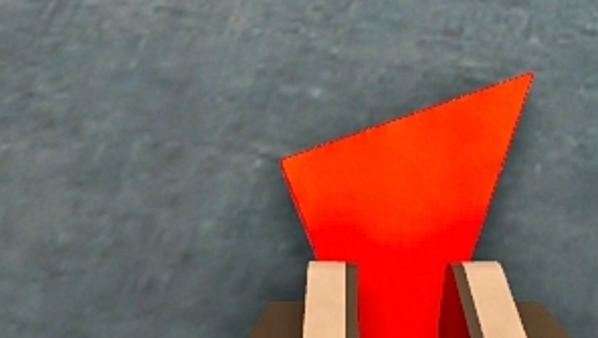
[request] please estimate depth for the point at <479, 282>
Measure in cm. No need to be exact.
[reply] 8 centimeters
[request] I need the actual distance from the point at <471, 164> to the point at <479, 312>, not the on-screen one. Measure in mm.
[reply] 34 millimeters
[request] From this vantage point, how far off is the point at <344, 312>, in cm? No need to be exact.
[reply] 8 centimeters
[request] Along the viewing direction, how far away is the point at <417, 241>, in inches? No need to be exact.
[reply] 4 inches
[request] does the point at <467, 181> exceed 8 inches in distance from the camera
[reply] no
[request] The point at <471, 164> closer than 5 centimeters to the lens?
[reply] no
